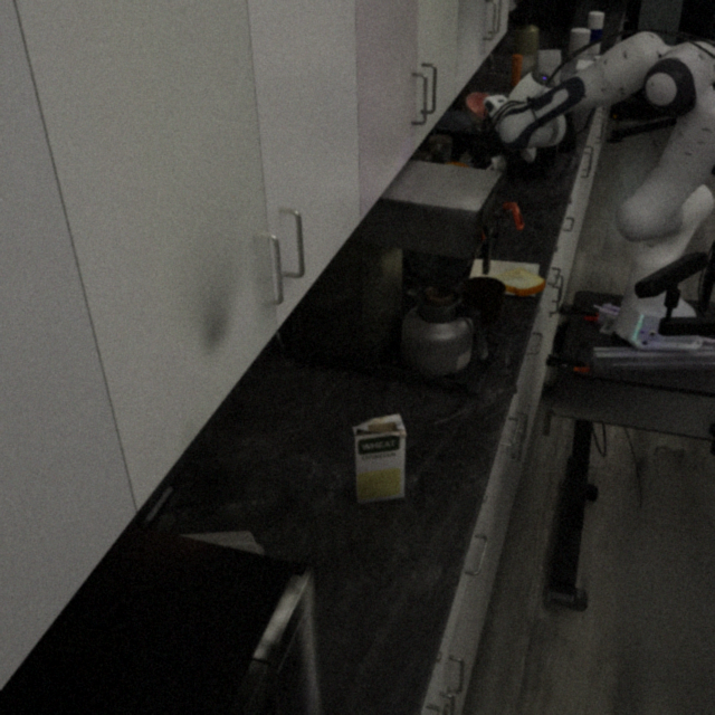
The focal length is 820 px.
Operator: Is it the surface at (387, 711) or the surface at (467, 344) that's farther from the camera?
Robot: surface at (467, 344)
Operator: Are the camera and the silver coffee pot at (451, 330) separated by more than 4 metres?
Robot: nope
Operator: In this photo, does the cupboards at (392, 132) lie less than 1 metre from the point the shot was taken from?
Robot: nope
